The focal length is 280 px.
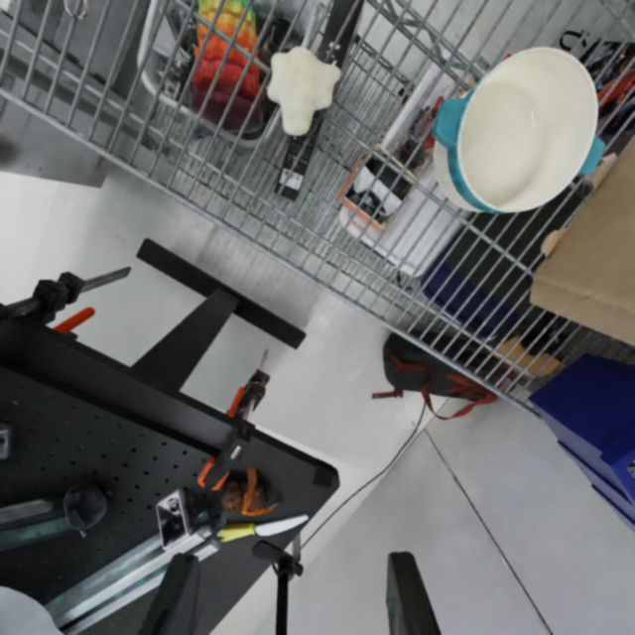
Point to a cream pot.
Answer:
(511, 140)

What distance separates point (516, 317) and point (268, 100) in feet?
2.935

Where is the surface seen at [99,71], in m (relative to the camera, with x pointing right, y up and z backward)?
(-0.495, 0.558, -0.647)

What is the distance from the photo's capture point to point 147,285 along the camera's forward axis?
1.032m

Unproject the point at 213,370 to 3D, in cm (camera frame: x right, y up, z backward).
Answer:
(-42.1, -21.6, -115.7)

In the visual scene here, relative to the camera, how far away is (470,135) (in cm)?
29.4

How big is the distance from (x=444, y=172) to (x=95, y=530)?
592mm

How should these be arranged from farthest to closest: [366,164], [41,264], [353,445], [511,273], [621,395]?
[353,445]
[41,264]
[511,273]
[366,164]
[621,395]

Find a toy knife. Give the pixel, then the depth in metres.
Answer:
[245,530], 0.388 metres

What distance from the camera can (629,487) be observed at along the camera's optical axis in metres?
0.280

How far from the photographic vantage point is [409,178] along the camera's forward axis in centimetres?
30.9

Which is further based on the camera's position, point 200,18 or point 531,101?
point 531,101

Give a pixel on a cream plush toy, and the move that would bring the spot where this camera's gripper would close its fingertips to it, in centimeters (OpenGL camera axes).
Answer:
(302, 72), offset (-0.7, 29.2, -14.7)

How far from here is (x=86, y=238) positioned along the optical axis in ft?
3.178

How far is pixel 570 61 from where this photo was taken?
0.233m

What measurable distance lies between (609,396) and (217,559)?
1.818ft

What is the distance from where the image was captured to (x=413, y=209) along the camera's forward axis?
71.5 centimetres

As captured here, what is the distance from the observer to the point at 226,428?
1.133ft

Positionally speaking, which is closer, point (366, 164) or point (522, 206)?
point (522, 206)

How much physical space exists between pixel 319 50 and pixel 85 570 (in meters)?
1.034
